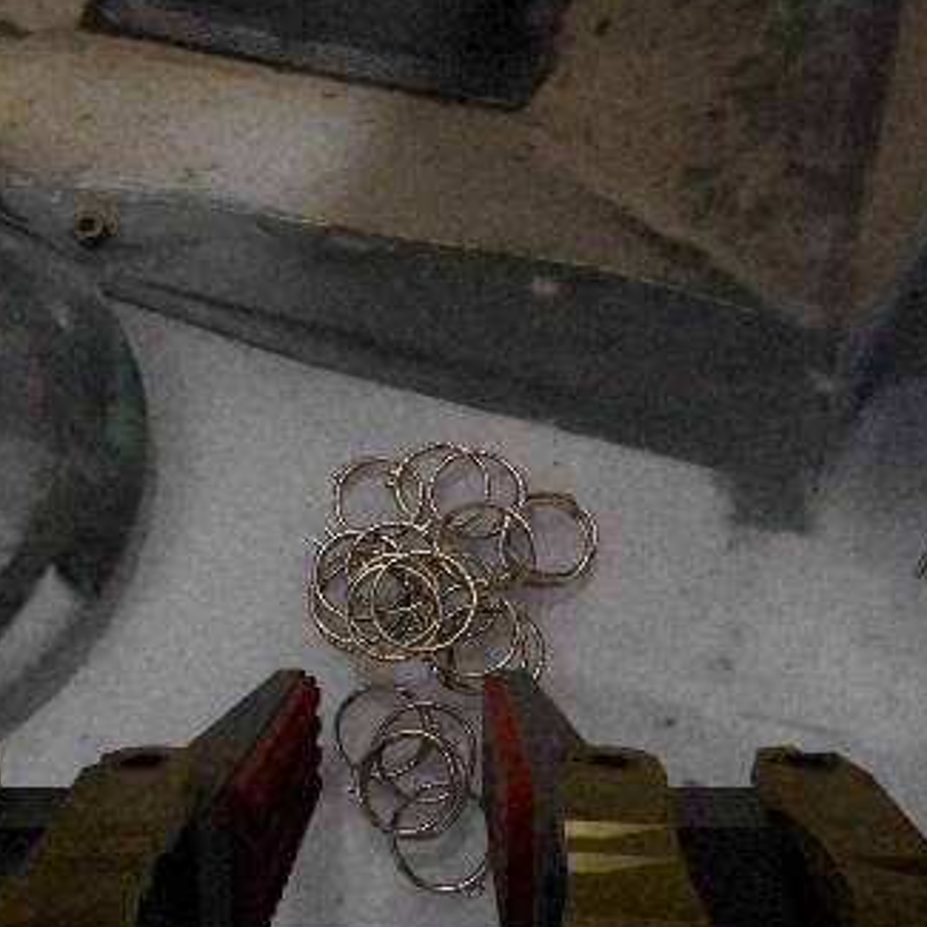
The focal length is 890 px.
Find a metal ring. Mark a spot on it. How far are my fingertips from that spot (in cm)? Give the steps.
Where the fingertips would meet: at (401, 740), depth: about 15.2 cm
Metal ring: at (469, 580), depth: about 16.0 cm
Ahead = object depth - fingertip depth = 16.0 - 15.2 = 0.8 cm
Right of the fingertips: about 1.2 cm
Down from the fingertips: about -2.7 cm
Straight-line distance = sqrt(ahead^2 + right^2 + down^2) = sqrt(0.8^2 + 1.2^2 + (-2.7)^2) = 3.1 cm
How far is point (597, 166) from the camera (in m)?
0.244
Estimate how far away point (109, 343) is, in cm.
17.6
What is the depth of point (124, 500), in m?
0.170
